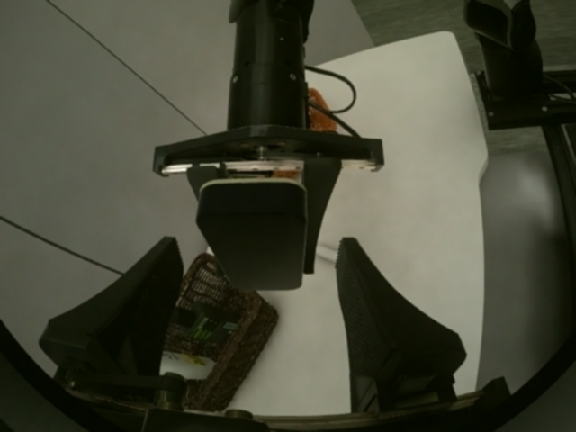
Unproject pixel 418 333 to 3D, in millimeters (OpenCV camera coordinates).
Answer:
(35, 31, 69)

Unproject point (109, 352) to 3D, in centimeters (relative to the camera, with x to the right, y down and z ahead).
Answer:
(-5.2, 4.0, 7.0)

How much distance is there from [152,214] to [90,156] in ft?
0.591

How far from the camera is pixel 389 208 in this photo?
476 millimetres

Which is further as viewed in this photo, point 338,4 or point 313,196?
point 338,4

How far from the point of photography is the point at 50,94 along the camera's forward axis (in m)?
0.390

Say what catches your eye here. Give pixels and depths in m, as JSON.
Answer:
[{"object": "black eraser", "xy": [233, 229], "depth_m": 0.133}]

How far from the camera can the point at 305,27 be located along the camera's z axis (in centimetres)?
22.0

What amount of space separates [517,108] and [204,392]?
2.141ft

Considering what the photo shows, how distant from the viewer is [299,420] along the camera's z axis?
0.070 m

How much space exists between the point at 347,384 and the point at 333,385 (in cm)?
2.3

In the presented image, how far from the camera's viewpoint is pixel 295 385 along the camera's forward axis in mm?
426

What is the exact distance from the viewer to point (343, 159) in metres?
0.204

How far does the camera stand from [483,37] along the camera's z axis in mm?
306

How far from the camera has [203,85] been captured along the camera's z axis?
717mm

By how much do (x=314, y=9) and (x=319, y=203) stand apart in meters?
1.049

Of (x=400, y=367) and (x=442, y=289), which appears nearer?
(x=400, y=367)

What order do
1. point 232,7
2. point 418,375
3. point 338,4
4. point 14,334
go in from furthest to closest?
1. point 338,4
2. point 14,334
3. point 232,7
4. point 418,375
